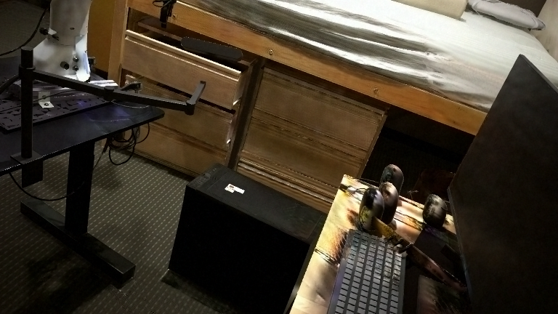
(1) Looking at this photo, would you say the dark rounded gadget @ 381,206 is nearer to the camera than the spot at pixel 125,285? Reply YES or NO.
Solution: YES
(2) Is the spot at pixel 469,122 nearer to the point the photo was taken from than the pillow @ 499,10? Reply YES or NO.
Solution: YES
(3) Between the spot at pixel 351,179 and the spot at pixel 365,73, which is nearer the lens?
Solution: It's the spot at pixel 351,179.
